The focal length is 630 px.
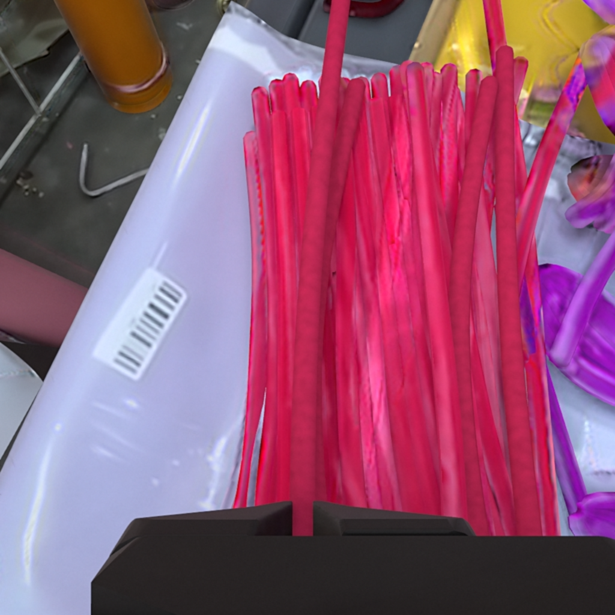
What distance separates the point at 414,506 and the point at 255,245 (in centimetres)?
11.2

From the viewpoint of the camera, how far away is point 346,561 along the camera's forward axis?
0.262 feet

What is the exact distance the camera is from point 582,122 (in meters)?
0.277

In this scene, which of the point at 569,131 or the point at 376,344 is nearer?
the point at 376,344

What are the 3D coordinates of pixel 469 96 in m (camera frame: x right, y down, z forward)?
(0.064, -0.084, 0.249)

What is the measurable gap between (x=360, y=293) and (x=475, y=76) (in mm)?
106

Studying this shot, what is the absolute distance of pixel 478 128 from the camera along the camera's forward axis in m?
0.232

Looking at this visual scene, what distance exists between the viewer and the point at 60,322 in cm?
59.6

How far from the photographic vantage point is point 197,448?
215 mm

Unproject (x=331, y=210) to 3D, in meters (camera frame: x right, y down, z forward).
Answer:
(0.009, -0.034, 0.222)

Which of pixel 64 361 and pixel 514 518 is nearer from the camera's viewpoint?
pixel 514 518

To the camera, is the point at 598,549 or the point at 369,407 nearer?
the point at 598,549

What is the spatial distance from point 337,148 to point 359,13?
0.125m

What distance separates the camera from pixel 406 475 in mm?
191

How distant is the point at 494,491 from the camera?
19.5 centimetres

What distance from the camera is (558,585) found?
2.89 inches

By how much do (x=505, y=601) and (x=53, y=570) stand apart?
179 mm

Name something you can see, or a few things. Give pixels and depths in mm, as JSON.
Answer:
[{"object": "thin purple rod", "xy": [564, 452], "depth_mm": 211}, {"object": "orange tube vase", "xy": [143, 77], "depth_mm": 857}, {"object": "pink pipe cleaners", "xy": [450, 413], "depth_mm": 183}]
